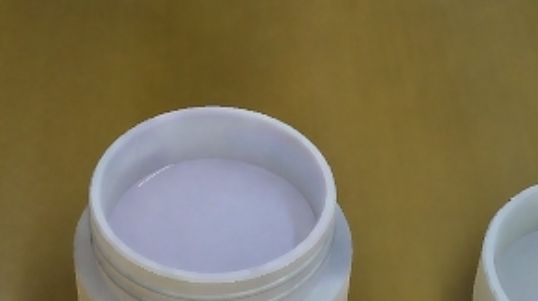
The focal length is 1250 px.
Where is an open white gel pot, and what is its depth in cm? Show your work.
Position in the image: (220, 255)
Edge pixels: (74, 264), (351, 264)
Size in the image = 351 − 74 = 277 px
Physical size ≈ 3.3 cm
Depth = focal length × physical size / size in the image = 1250 × 3.3 / 277 = 14.9 cm
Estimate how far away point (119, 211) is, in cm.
15.5
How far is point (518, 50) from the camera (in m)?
0.202
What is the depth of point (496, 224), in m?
0.159
